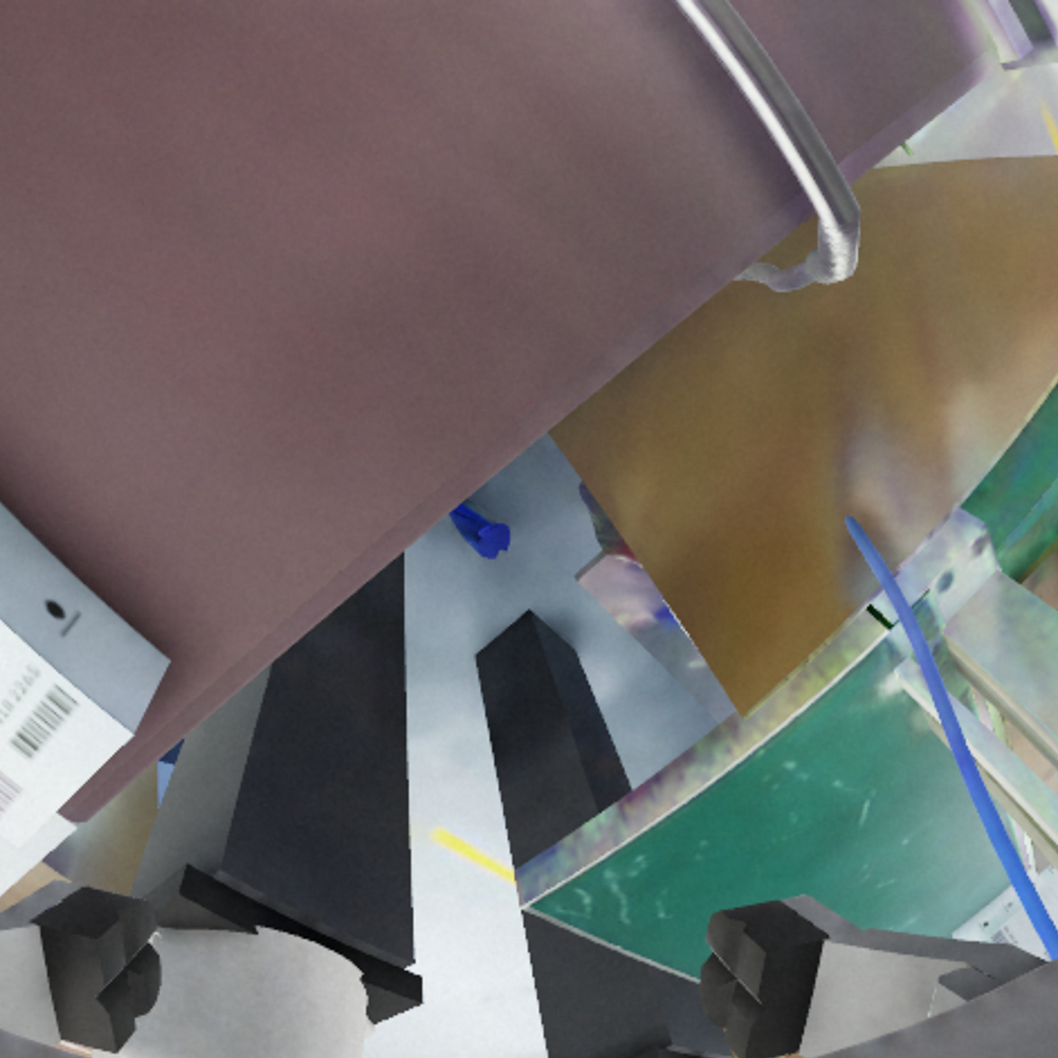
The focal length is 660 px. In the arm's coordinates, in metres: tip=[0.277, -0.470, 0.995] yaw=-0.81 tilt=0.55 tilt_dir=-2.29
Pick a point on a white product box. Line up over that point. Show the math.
White product box: pixel (41, 668)
Spot straight below the gripper: (405, 317)
Gap right in the picture ≈ -0.091 m
Gap up in the picture ≈ -0.002 m
Picture right, in the arm's axes = (cos(yaw), sin(yaw)) = (cos(-0.81), sin(-0.81)) = (0.689, -0.724)
Picture up, in the arm's axes = (-sin(yaw), cos(yaw)) = (0.724, 0.689)
Move = gap right · picture right + gap up · picture up = -0.091 · (0.689, -0.724) + (-0.002) · (0.724, 0.689) = (-0.064, 0.065) m
Goal = tip + move = (0.277, -0.470) + (-0.064, 0.065) = (0.213, -0.405) m
Distance to move = √((-0.064)² + 0.065²) = 0.091 m
Lined up before moving (within 0.02 m)? 0.091 ≥ 0.02, so no
